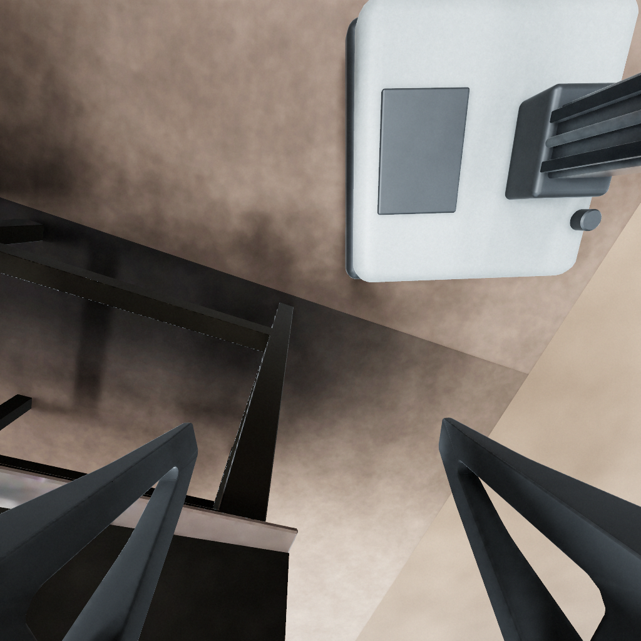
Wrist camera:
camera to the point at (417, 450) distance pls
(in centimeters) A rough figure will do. 102 cm
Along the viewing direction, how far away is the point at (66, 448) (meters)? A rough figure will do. 0.95 m
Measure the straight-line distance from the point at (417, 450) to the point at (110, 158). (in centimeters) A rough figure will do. 118 cm
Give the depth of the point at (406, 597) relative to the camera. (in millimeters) 1277 mm
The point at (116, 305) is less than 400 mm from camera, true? no
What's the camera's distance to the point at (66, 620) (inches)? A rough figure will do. 6 in
